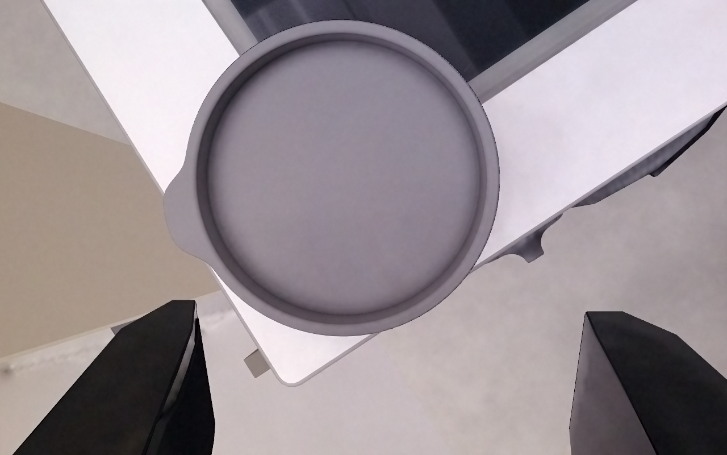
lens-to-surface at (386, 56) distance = 0.149 m.
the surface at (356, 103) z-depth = 0.151 m.
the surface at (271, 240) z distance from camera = 0.156 m.
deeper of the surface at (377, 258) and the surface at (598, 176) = The surface at (598, 176).
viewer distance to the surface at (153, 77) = 0.234 m.
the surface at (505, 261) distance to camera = 0.902 m.
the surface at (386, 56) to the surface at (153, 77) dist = 0.114 m.
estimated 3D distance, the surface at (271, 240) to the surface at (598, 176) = 0.121 m.
